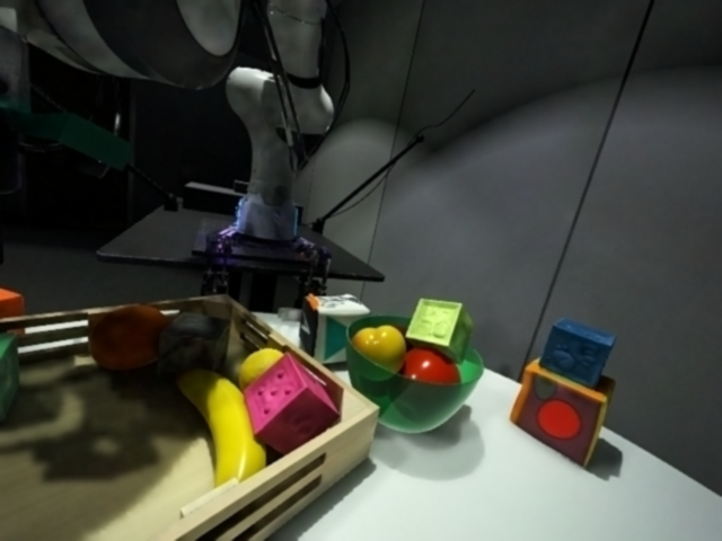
Measured from the camera, the closer of the yellow banana at <221, 411> and the orange fruit at <129, 347> is the yellow banana.
The distance between the camera and the blue block at <573, 352> comes out to 13 in.
In the real scene, the blue block at <573, 352> and the yellow banana at <221, 411> are separated by 14 in, point to point.
Measured from the camera, the grey block at <202, 333> is 13 in away.
The photo places the yellow-green block at <455, 326> at a depth of 13 in.
Looking at the magenta block at <291, 402> and the multicoloured cube at <538, 411>, what sits nearer the lens is the magenta block.
